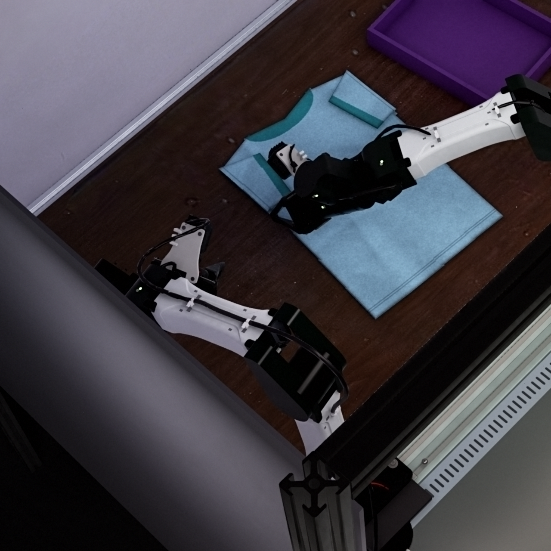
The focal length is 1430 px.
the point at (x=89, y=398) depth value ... 5.8 ft
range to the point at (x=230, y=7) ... 8.4 ft
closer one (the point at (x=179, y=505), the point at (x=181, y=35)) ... the point at (x=179, y=505)
